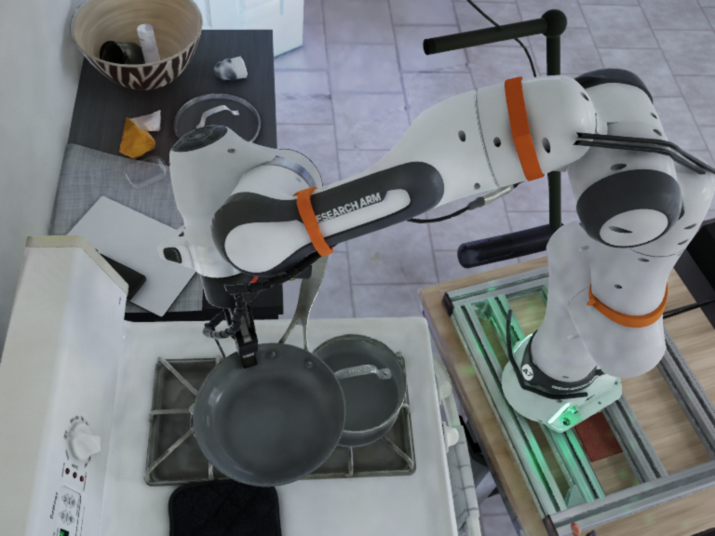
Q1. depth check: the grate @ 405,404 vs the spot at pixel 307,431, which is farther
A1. grate @ 405,404

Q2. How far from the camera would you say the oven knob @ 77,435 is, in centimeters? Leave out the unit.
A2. 94

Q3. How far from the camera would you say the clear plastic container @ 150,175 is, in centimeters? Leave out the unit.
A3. 169

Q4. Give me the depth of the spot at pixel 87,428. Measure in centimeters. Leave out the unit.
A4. 98

